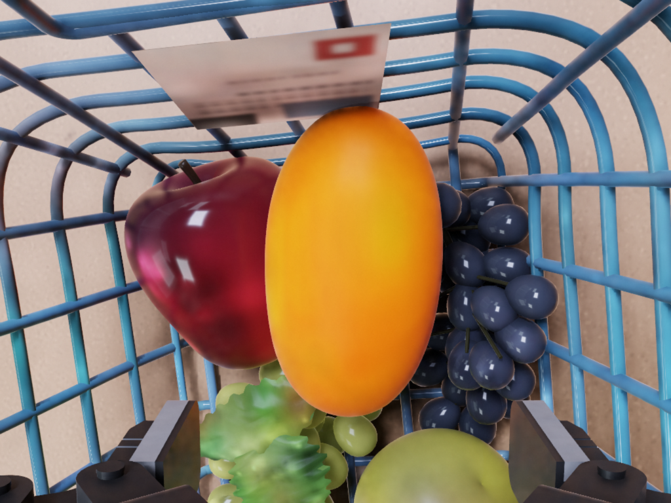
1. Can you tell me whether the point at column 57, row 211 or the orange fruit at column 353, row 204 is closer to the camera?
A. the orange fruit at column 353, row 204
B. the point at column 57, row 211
A.
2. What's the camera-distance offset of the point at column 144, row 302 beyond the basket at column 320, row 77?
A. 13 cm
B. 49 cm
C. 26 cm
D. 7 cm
A.
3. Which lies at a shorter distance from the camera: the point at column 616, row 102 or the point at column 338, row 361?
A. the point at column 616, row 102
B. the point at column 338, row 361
B.
